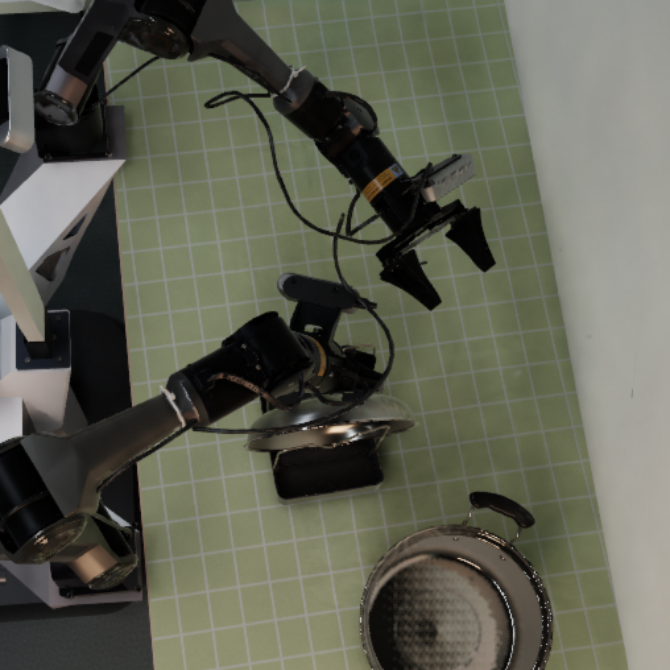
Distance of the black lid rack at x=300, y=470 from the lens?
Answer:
approx. 1.43 meters
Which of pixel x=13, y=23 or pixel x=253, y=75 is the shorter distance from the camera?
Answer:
pixel x=253, y=75
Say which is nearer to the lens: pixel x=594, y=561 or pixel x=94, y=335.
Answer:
pixel x=594, y=561
